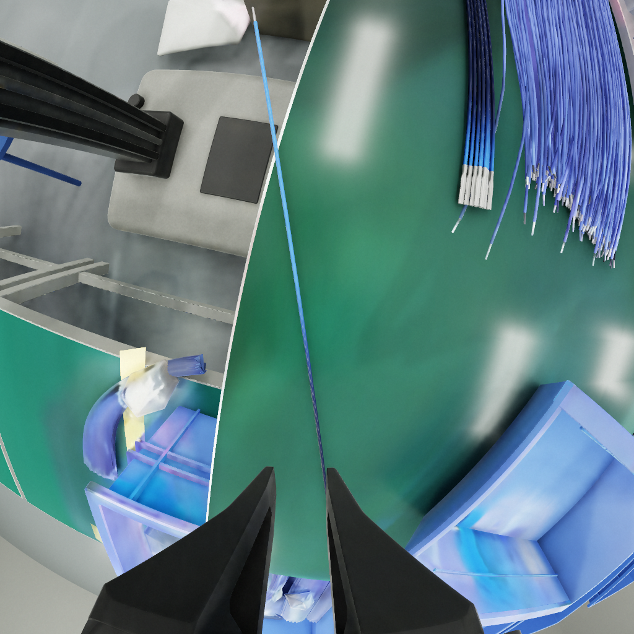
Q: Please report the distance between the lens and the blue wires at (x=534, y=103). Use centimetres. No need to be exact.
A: 10 centimetres
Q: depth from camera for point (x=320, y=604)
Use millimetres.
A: 479 millimetres
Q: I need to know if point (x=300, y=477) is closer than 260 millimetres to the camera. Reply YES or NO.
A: YES
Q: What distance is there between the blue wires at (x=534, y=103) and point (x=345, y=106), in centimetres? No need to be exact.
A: 9 centimetres
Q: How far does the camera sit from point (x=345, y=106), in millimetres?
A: 110 millimetres
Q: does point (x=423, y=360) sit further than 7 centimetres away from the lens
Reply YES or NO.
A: YES
